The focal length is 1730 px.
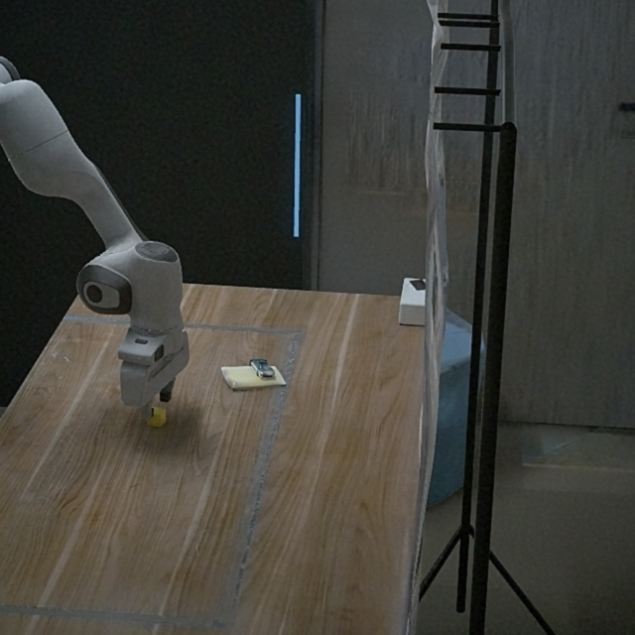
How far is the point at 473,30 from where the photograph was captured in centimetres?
453.8

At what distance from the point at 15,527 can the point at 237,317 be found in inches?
35.02

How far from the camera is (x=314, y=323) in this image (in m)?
3.402

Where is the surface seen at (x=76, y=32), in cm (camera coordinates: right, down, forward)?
(-63.5, -75.2, 455.6)

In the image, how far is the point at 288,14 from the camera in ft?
14.713

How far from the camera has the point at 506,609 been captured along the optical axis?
4064 millimetres

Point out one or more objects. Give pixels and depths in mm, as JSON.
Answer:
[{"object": "pale yellow sponge", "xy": [238, 382], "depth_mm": 3116}]

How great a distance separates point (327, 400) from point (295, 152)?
5.430ft

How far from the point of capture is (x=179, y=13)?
14.798 ft

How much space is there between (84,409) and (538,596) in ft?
4.983

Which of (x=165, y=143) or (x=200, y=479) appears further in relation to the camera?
(x=165, y=143)

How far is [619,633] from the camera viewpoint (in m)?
3.980

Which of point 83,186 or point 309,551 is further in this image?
point 83,186

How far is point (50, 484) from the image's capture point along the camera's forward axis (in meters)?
2.778

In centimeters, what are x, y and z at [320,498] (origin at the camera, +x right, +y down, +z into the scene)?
(0.6, 28.9, 275.2)

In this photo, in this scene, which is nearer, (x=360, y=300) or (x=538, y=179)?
(x=360, y=300)

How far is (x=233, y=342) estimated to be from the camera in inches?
130.33

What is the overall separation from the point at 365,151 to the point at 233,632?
247.6 centimetres
